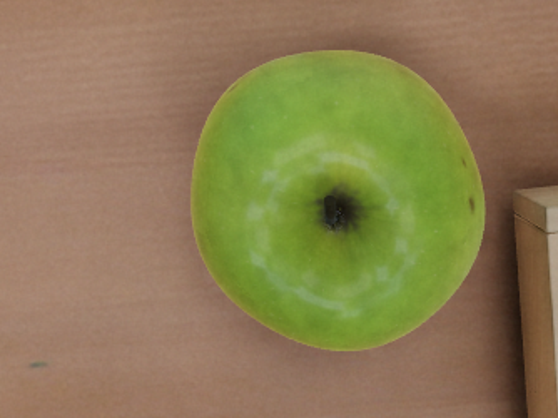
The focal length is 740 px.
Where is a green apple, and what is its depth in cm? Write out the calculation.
Location: (339, 149)
Edge pixels: (337, 50), (337, 350)
Size in pixels = 350 - 50 = 300 px
True size ~ 7.2 cm
Depth = focal length * true size / size in pixels = 740 * 7.2 / 300 = 17.8 cm
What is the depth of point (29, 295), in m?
0.244
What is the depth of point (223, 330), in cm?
24.6
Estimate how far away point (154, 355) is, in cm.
24.7
